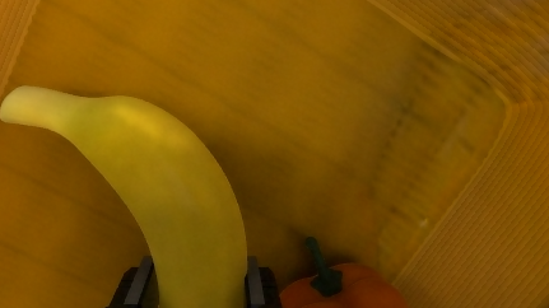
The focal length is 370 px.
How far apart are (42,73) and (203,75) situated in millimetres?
84

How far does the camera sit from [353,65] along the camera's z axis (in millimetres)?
208

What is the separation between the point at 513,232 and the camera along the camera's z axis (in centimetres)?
21.3

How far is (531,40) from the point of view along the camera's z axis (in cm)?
19.5

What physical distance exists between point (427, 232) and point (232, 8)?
17.2cm

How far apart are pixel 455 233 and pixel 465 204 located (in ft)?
0.06

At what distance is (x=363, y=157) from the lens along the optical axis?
22.1 centimetres

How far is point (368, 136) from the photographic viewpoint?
21.9cm

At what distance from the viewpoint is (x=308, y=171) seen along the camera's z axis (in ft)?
0.71

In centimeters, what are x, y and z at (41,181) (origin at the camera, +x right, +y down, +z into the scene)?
(-13.2, 1.5, 19.3)

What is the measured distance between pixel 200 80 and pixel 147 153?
0.275ft

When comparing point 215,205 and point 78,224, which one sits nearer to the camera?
point 215,205

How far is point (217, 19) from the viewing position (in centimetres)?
19.2

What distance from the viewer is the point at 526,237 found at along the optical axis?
0.21 meters

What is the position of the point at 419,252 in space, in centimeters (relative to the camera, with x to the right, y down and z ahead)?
(8.6, 6.1, 23.9)

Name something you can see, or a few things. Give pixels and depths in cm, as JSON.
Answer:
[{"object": "yellow banana", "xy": [168, 173], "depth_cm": 12.4}]

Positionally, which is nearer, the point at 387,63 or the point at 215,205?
the point at 215,205

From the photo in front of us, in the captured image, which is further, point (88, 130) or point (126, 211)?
point (126, 211)
